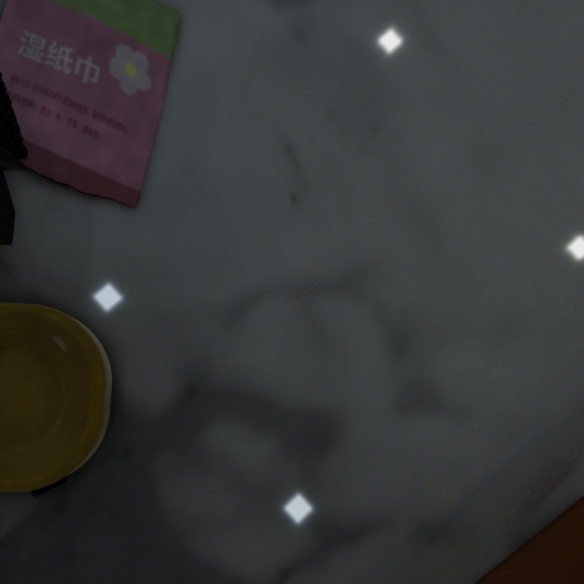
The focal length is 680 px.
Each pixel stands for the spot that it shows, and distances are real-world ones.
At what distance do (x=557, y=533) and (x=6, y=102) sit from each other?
0.193m

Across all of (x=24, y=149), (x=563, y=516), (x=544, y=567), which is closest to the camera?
(x=24, y=149)

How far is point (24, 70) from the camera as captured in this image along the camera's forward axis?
8.36 inches

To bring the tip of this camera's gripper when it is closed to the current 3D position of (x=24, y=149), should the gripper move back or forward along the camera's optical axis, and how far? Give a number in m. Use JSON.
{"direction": "back", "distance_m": 0.024}

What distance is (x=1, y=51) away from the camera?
0.213m

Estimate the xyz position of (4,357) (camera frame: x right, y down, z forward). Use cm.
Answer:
(-7.8, 1.8, 18.5)

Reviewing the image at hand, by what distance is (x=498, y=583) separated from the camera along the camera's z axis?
199 millimetres

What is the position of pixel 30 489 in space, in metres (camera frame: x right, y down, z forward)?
(-0.070, 0.053, 0.182)

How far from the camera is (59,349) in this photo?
18.6cm

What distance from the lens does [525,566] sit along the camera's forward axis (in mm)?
199

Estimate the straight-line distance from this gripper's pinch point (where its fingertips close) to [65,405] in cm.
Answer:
1.7

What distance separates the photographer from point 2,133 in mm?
157

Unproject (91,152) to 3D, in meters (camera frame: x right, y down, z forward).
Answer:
(-0.063, -0.043, 0.212)

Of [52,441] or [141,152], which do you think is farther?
[141,152]

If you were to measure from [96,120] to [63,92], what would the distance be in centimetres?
1.3

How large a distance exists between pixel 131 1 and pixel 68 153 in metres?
0.056

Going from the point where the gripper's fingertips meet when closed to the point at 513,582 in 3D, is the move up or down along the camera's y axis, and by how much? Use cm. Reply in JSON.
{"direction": "down", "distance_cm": 5.4}

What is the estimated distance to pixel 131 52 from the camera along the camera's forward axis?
8.58 inches

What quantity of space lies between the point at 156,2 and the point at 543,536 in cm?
21.0

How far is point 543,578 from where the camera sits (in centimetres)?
18.7

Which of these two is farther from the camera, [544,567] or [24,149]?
[544,567]

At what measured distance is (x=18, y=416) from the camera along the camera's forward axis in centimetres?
18.3

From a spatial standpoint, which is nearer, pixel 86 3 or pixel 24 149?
pixel 24 149

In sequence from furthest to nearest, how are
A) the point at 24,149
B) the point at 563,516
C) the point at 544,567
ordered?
the point at 563,516 → the point at 544,567 → the point at 24,149

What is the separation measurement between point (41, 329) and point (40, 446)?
3.2cm

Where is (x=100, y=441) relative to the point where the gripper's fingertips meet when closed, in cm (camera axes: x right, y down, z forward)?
(2.1, 1.4, 0.5)
